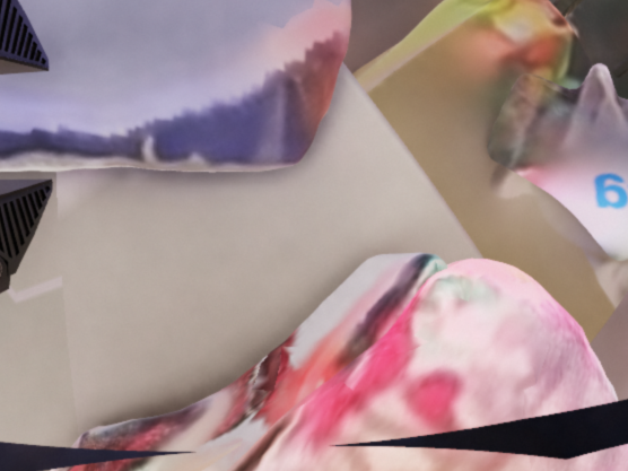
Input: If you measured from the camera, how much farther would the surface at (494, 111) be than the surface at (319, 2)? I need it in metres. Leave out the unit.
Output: 0.339
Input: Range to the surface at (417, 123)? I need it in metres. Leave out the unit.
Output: 0.552
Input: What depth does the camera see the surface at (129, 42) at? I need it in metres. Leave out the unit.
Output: 0.215
